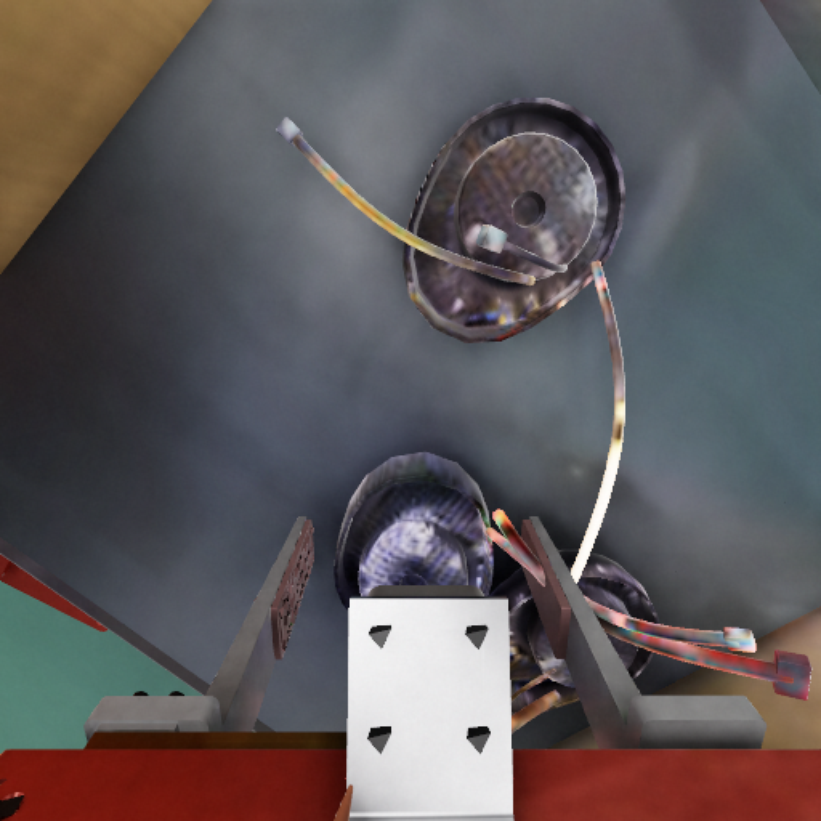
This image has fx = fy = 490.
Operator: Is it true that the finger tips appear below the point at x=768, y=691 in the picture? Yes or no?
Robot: no
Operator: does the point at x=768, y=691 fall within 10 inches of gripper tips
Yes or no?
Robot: yes
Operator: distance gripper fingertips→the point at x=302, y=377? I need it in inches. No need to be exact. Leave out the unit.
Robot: 3
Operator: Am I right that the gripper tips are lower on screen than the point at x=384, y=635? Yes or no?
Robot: no
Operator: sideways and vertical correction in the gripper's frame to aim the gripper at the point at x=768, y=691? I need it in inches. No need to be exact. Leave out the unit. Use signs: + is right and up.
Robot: [7, -3]
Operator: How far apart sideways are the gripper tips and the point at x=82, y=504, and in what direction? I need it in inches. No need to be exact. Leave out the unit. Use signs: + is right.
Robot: -6
